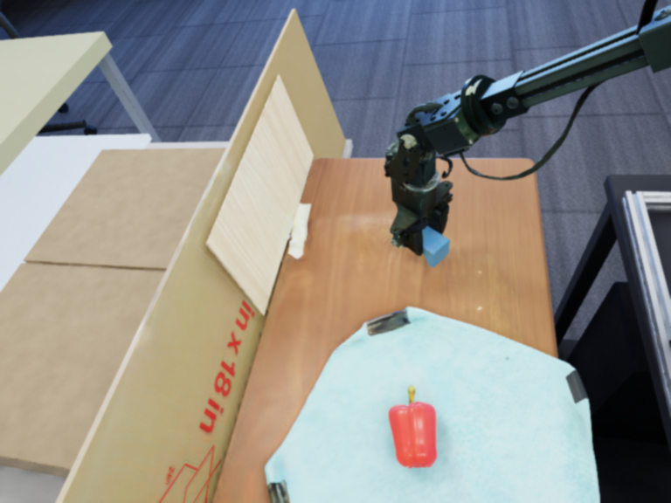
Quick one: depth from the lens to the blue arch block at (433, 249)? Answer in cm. It's roughly 53 cm from the lens.
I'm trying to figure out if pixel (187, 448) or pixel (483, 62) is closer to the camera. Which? Pixel (187, 448) is nearer the lens.
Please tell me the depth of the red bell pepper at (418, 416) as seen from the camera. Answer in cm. That's 42 cm.
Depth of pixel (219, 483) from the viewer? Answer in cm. Depth: 46 cm.
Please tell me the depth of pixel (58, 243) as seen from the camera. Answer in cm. Looks like 69 cm.
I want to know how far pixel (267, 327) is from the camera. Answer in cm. Looks like 57 cm.
